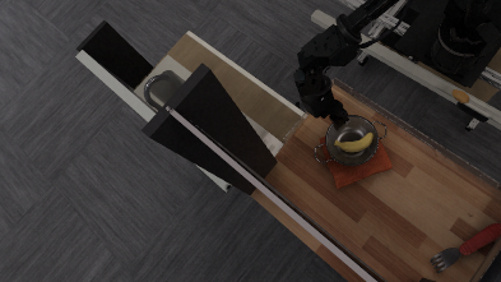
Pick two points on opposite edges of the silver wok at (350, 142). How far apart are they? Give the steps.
Actual size ≈ 9.8 cm
Edge pixels: (348, 165), (353, 115)
Size in pixels = √((353 - 348)² + (165 - 115)²) = 50 px
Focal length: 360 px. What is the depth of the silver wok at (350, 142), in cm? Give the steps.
Distance = focal length × actual size / size in pixels = 360 × 9.8 / 50 = 70.6 cm
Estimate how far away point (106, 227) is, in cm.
139.0
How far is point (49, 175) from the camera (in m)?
1.514
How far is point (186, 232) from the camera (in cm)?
132.5
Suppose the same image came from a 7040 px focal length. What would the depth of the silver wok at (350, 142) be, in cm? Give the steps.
Distance = focal length × actual size / size in pixels = 7040 × 9.8 / 50 = 1379.8 cm
